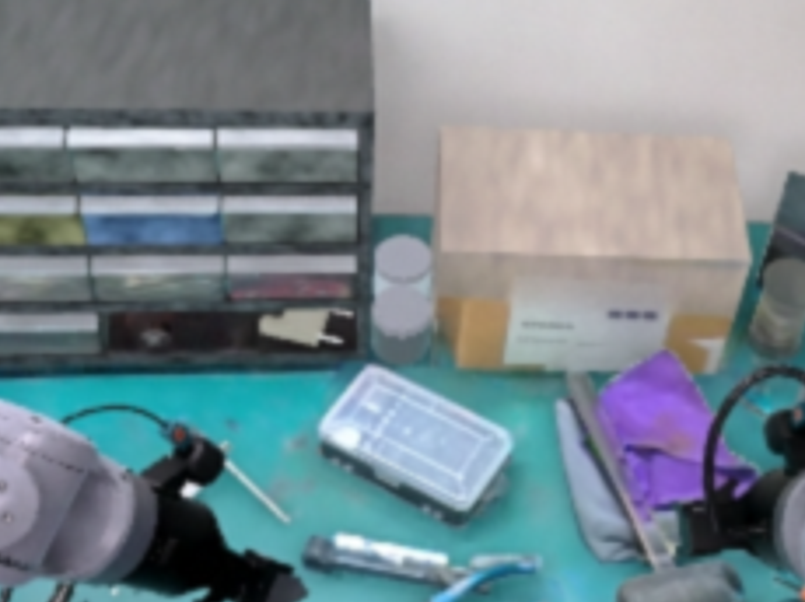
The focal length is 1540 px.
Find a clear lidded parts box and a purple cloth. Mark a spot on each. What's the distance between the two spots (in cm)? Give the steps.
Clear lidded parts box: at (404, 439), depth: about 136.8 cm
Purple cloth: at (652, 393), depth: about 144.8 cm
Difference in the image plane: about 22.8 cm
Depth difference = 144.8 - 136.8 = 8.0 cm
Total distance = sqrt(difference in the image plane^2 + depth difference^2) = sqrt(22.8^2 + 8.0^2) = 24.2 cm
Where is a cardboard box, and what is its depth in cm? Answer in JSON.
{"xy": [565, 264], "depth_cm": 138.3}
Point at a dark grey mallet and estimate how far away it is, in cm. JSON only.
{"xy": [712, 596], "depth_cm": 128.8}
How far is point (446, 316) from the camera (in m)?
1.429
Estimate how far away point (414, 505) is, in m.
1.368
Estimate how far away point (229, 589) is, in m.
1.011
